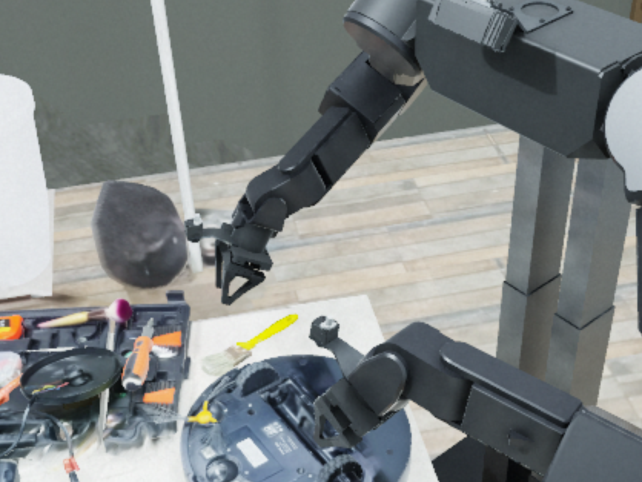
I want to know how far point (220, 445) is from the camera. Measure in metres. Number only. 1.40
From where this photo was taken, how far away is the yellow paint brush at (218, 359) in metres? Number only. 1.61
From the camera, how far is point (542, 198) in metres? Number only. 1.31
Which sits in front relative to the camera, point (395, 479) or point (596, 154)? point (596, 154)
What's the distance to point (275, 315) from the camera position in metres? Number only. 1.71
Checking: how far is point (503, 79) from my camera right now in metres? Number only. 1.07
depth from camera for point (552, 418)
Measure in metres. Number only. 0.96
